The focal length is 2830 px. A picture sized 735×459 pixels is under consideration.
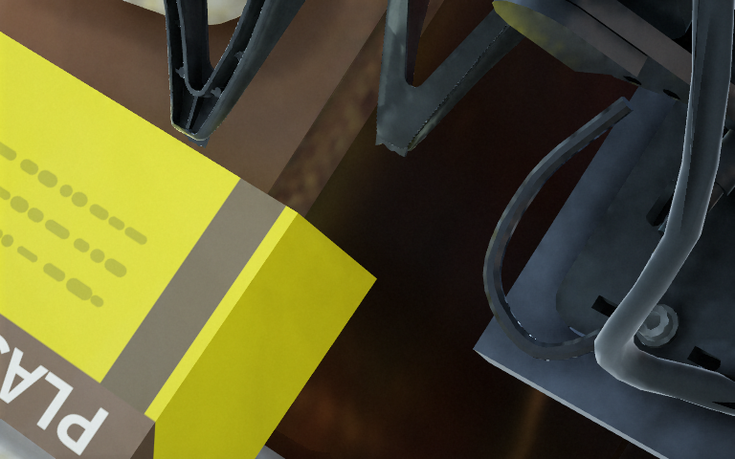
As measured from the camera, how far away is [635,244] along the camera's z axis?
81.5 centimetres

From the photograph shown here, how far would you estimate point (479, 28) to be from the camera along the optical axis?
2.856 feet

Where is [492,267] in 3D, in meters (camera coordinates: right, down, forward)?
(0.036, 0.011, 0.807)

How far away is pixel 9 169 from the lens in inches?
35.00

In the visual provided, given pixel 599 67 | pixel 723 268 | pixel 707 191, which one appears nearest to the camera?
pixel 707 191

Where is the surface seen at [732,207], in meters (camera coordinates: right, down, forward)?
(0.104, -0.006, 0.806)

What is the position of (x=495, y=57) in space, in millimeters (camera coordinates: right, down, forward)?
(40, -53, 875)

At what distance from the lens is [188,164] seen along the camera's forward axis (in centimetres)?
85.8

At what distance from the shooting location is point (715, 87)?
660mm

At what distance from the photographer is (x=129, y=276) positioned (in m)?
0.852

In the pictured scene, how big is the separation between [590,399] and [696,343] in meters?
0.038

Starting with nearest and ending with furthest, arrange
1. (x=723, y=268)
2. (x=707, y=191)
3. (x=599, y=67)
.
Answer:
(x=707, y=191) → (x=599, y=67) → (x=723, y=268)

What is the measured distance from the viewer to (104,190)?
0.869 meters

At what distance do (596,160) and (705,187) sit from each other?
6.61 inches

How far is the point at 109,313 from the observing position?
2.789 feet

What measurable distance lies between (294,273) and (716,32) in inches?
8.90

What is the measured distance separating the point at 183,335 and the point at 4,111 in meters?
0.112

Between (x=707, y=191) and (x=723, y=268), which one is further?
(x=723, y=268)

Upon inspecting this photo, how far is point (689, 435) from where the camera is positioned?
0.796m

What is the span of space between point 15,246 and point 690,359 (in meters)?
0.218

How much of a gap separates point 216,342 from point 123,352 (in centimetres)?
3.0

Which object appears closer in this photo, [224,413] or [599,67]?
[599,67]

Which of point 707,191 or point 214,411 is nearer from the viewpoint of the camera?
point 707,191
